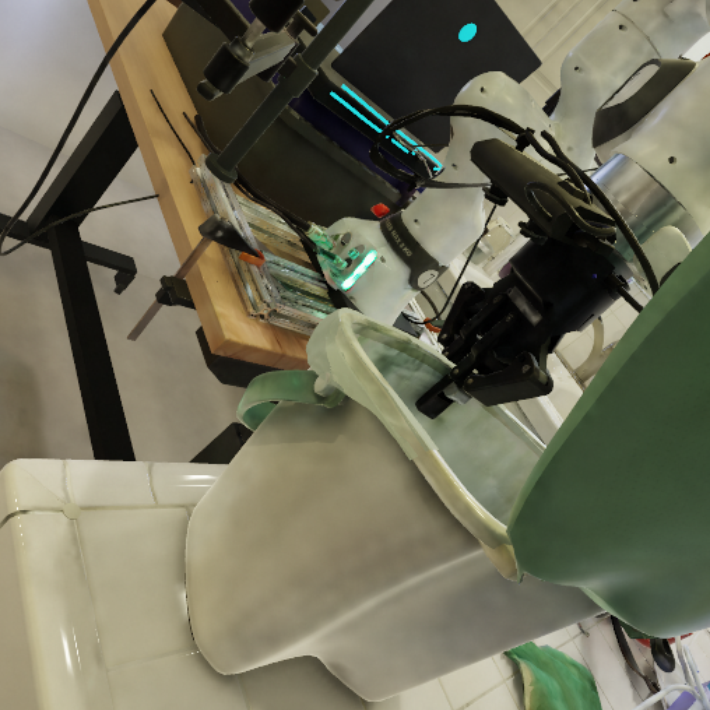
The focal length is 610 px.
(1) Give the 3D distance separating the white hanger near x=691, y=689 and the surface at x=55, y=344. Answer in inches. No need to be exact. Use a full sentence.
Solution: The distance from the white hanger near x=691, y=689 to the surface at x=55, y=344 is 66 inches.
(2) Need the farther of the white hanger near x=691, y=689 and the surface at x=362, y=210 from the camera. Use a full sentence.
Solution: Depth comparison of the white hanger near x=691, y=689 and the surface at x=362, y=210: the farther is the surface at x=362, y=210.
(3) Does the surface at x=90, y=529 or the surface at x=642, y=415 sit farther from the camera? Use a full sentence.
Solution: Comparing how far the surface at x=90, y=529 and the surface at x=642, y=415 are from the camera, the farther is the surface at x=90, y=529.
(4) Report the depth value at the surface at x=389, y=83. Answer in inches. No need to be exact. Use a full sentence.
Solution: Along the camera's viewing axis, the surface at x=389, y=83 is 43 inches out.
